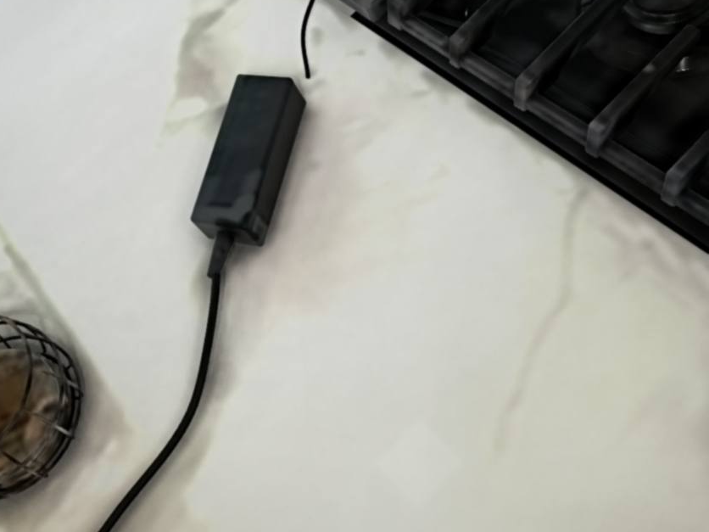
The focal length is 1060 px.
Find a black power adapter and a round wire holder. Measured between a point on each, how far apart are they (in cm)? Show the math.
Black power adapter: at (243, 176), depth ~ 72.3 cm
Round wire holder: at (13, 323), depth ~ 69.6 cm
Gap in the image plane ~ 17.8 cm
Depth gap = 72.3 - 69.6 = 2.7 cm
Straight-line distance = sqrt(gap in the image plane**2 + depth gap**2) = sqrt(17.8**2 + 2.7**2) = 18.0 cm
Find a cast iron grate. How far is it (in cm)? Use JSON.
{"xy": [415, 2], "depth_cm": 75.7}
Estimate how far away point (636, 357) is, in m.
0.59
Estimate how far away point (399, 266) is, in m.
0.68
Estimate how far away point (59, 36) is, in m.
0.92
